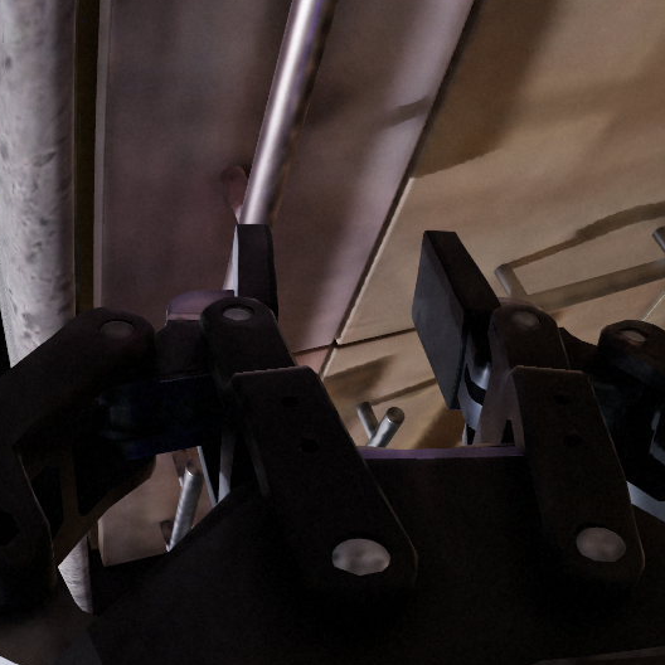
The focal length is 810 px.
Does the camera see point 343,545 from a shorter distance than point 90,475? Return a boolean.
true

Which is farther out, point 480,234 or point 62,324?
point 480,234

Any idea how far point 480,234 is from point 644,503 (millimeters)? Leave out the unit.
275

